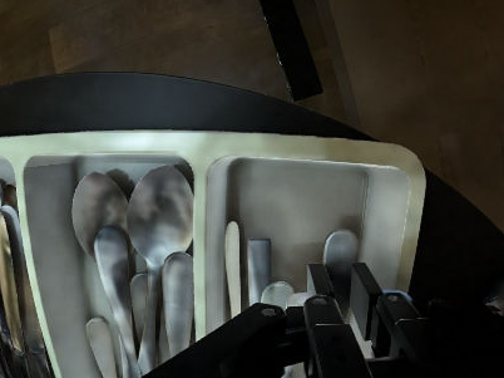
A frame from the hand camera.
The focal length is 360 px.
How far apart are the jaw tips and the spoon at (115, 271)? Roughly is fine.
Looks like 0.12 m.

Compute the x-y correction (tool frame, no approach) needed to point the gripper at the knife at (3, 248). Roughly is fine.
Slide 0.20 m left and 0.01 m up.

